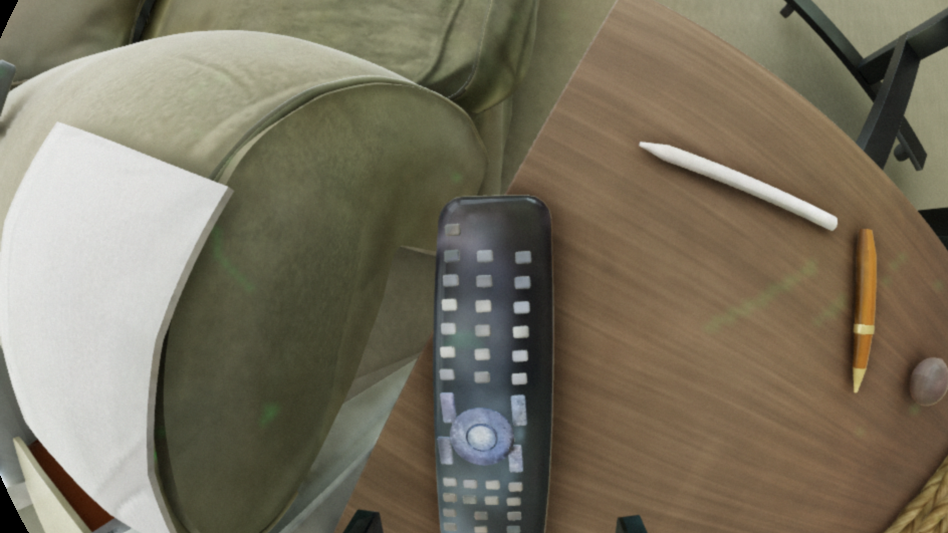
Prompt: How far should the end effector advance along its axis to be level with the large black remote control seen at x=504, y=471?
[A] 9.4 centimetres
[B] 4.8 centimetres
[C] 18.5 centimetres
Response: [B] 4.8 centimetres

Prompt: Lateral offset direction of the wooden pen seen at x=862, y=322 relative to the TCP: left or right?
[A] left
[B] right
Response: [B] right

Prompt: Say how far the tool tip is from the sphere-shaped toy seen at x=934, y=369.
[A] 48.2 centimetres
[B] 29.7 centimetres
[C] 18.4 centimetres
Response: [B] 29.7 centimetres

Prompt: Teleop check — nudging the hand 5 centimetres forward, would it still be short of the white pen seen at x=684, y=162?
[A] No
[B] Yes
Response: [B] Yes

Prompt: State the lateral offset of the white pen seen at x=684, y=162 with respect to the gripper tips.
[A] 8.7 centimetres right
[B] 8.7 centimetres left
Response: [A] 8.7 centimetres right

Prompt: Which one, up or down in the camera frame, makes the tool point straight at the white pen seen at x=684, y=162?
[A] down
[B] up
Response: [B] up

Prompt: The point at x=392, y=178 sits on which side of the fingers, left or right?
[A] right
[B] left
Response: [B] left

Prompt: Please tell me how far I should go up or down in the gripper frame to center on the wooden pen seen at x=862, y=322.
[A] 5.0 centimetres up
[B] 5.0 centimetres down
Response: [A] 5.0 centimetres up

